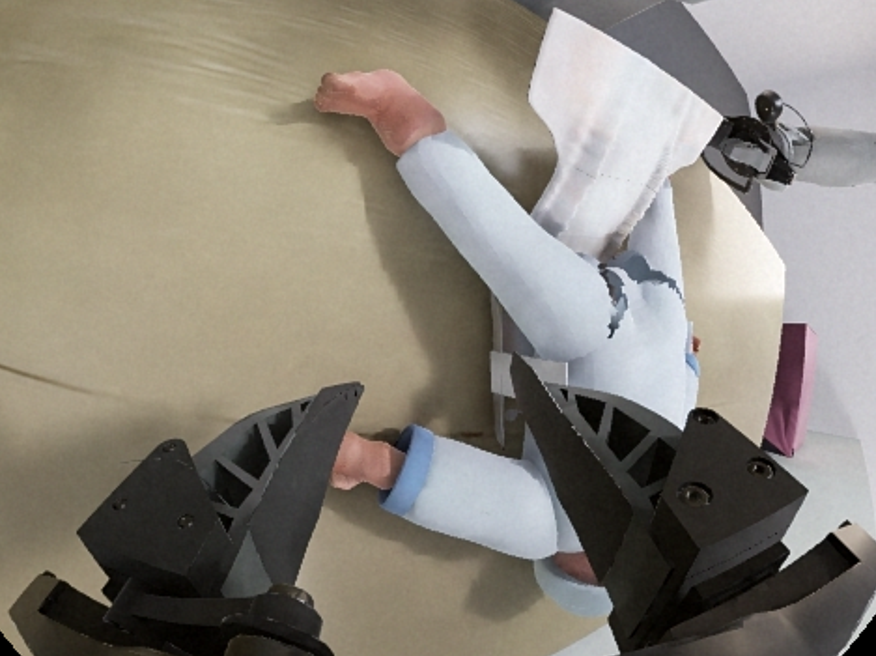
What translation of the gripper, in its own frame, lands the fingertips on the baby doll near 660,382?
169 mm right, 62 mm down, 98 mm forward.
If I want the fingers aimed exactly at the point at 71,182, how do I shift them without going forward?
220 mm left, 88 mm up.
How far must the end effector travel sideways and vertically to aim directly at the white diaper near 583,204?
116 mm right, 61 mm up.
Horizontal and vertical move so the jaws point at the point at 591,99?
99 mm right, 127 mm up.
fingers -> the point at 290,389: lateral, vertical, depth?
88 mm left, 52 mm down, 84 mm forward.
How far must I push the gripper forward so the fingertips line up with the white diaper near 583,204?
155 mm.
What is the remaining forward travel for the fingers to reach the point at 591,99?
101 mm.
